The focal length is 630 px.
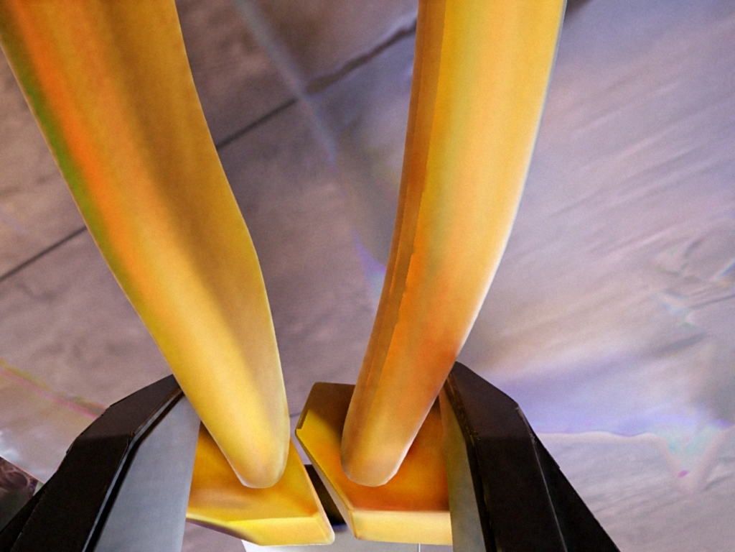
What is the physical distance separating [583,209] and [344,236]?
56 millimetres

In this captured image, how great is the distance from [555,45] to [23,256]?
0.140 metres

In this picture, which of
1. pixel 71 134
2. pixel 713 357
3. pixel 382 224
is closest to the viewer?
pixel 71 134

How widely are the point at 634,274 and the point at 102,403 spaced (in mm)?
153

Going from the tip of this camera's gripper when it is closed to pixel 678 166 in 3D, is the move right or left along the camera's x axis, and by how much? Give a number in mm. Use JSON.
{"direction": "right", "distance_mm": 76}

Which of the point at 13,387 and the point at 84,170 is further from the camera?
the point at 13,387

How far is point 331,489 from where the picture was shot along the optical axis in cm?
9.9

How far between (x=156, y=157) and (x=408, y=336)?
0.036m

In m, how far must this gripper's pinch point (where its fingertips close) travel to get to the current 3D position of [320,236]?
0.054

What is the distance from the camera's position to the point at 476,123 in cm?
6.1

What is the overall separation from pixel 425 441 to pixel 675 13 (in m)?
0.092

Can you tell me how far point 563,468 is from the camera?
203 millimetres

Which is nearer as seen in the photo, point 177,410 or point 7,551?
point 7,551

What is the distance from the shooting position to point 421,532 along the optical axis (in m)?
0.100

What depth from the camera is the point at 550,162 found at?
0.138 m

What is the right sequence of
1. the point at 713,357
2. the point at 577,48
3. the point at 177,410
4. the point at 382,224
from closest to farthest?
1. the point at 177,410
2. the point at 577,48
3. the point at 382,224
4. the point at 713,357

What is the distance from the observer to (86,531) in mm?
61

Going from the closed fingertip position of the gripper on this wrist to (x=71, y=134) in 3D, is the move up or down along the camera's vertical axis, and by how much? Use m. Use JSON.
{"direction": "up", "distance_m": 0.030}

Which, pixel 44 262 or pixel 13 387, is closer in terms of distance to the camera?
pixel 44 262

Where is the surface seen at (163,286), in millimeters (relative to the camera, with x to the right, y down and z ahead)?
(-24, 1, 73)

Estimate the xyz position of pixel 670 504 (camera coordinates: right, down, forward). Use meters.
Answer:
(0.103, 0.078, 0.214)

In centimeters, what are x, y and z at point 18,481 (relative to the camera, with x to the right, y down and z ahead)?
(-80.8, 47.4, 145.7)

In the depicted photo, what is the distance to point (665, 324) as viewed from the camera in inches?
6.53

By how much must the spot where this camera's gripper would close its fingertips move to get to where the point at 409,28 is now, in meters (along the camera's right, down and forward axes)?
(0.015, -0.064, 0.019)

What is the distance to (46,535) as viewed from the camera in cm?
6.0

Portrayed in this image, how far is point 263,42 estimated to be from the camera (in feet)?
0.404
